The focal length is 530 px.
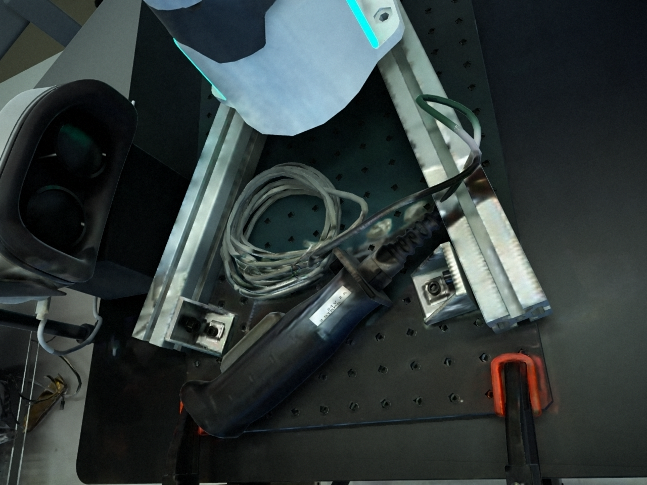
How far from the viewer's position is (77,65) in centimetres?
128.4

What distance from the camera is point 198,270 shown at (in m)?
0.478

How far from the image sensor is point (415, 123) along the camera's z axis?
41.3cm

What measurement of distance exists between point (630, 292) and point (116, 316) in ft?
1.575

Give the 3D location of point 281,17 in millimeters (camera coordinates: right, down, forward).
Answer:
(-29, -153, 356)

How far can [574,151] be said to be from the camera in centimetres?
40.0

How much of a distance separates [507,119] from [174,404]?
0.389m

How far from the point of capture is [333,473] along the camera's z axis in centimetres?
40.2

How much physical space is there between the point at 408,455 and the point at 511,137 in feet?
0.857

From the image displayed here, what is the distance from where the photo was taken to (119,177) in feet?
1.555

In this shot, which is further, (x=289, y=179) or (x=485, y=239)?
(x=289, y=179)

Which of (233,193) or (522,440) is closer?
(522,440)

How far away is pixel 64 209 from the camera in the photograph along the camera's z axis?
423 mm

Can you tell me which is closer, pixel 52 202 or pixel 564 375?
pixel 564 375

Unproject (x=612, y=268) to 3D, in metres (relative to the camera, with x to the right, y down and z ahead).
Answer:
(0.199, 0.018, 0.362)

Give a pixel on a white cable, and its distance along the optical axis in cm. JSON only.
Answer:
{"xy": [97, 317], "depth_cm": 55.5}

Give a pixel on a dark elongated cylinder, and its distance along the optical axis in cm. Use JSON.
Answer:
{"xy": [279, 359], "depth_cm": 39.3}

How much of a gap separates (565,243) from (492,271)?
67 millimetres

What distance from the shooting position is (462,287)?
34.9cm
